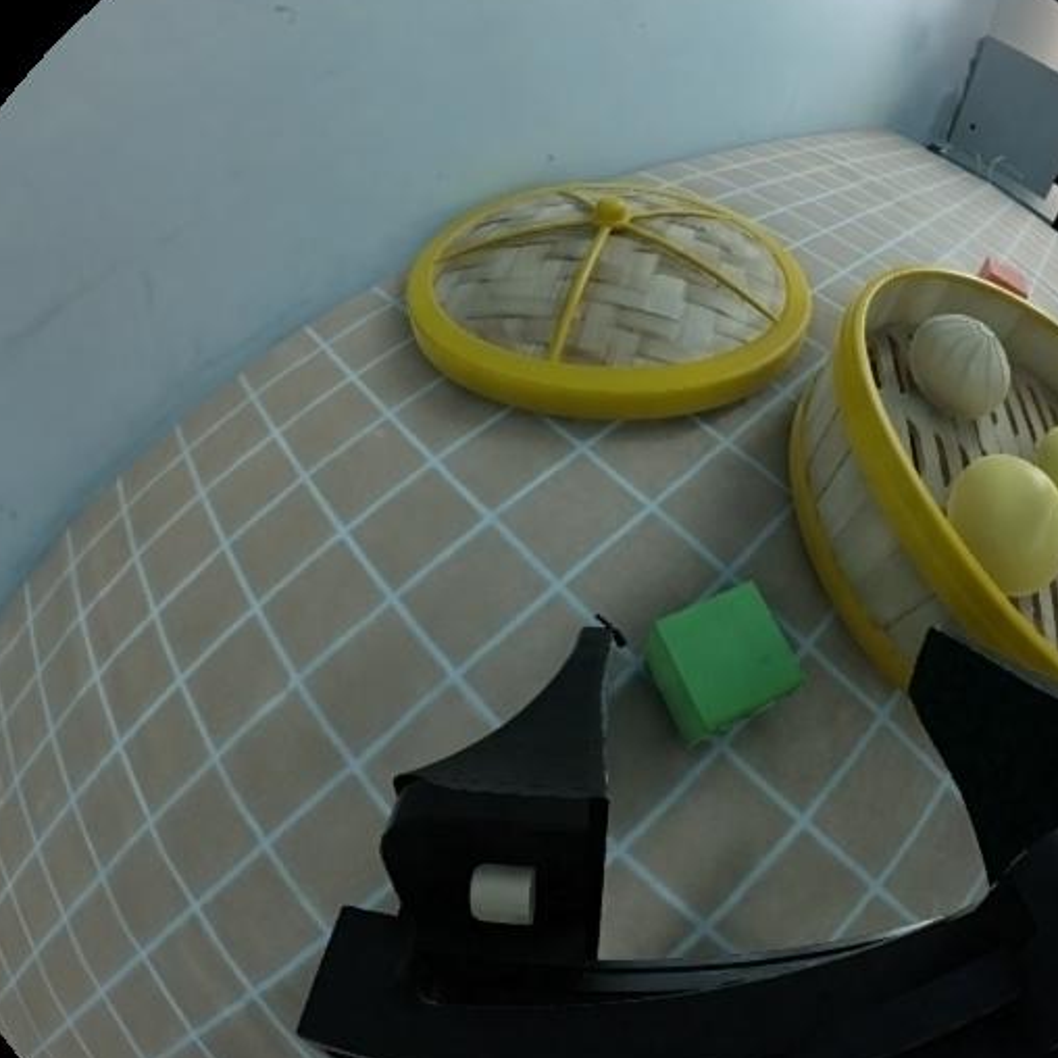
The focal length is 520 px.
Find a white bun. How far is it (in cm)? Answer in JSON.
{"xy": [961, 382], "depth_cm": 17.1}
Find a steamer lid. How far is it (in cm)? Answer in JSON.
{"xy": [617, 290], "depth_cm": 21.3}
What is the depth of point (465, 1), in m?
0.150
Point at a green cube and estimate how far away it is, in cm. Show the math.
Position in the image: (719, 655)
Edges: (693, 606), (748, 716)
Apparent size = √((748 − 693)² + (716 − 606)²) = 123 px
True size ≈ 3.5 cm
Distance from the camera = focal length × true size / apparent size = 520 × 3.5 / 123 = 14.8 cm
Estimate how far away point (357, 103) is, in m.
0.169
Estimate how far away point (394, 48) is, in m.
0.154
